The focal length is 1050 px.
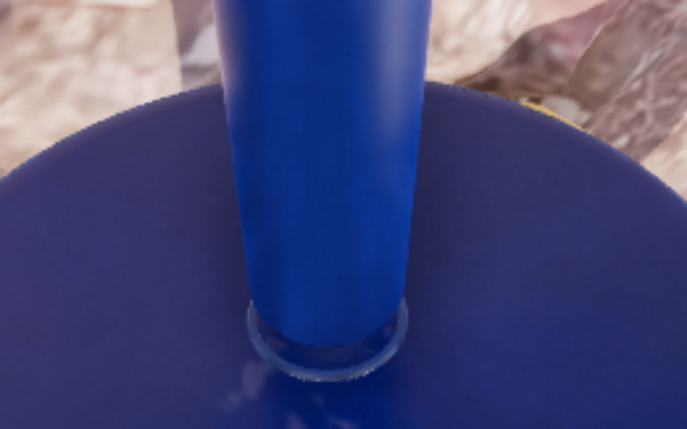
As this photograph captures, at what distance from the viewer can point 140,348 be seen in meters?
0.06

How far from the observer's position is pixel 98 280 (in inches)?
2.59

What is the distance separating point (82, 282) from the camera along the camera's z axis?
6.6 cm

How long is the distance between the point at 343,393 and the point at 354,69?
0.02 m

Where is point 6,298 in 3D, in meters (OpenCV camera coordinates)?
(-0.021, 0.005, 0.065)

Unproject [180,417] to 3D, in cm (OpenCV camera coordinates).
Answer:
(-0.9, 1.1, 5.8)

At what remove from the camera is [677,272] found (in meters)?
0.07

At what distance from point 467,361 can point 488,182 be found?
0.053 feet

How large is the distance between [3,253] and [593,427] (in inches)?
1.49

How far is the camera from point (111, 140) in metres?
0.08

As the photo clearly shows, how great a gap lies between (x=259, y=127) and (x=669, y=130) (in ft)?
1.29

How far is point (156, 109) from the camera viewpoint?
80 mm

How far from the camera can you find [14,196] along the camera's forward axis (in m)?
0.07

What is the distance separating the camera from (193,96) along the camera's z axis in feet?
0.27

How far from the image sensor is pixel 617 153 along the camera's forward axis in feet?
0.25

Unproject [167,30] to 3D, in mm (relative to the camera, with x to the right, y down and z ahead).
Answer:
(-38, -40, 228)

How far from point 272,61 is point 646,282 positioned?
1.27 inches
